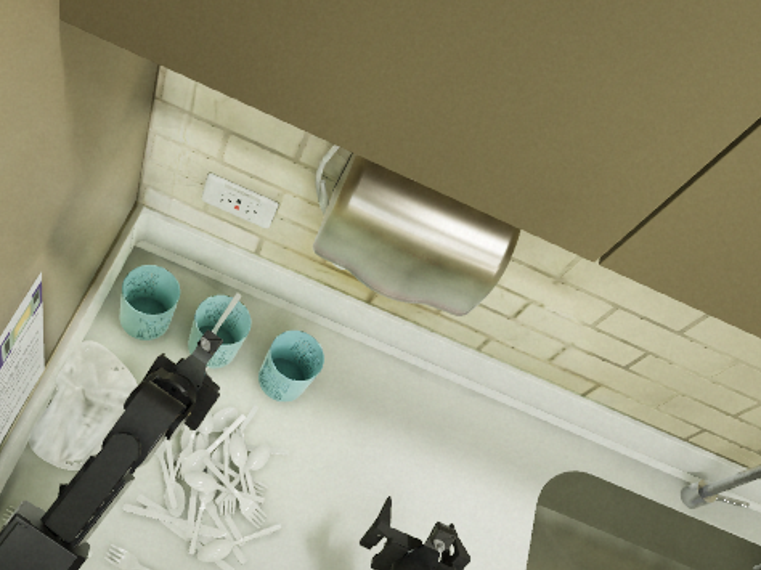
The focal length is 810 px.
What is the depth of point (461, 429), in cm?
147.8
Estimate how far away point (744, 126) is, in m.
0.556
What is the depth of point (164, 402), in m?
1.035
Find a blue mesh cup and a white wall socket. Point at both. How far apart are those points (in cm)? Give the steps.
Blue mesh cup: at (142, 325), depth ≈ 131.4 cm
White wall socket: at (252, 209), depth ≈ 128.8 cm
Gap across the image ≈ 25.9 cm
Depth gap = 131.4 - 128.8 = 2.6 cm
Distance = sqrt(gap across the image^2 + depth gap^2) = sqrt(25.9^2 + 2.6^2) = 26.0 cm
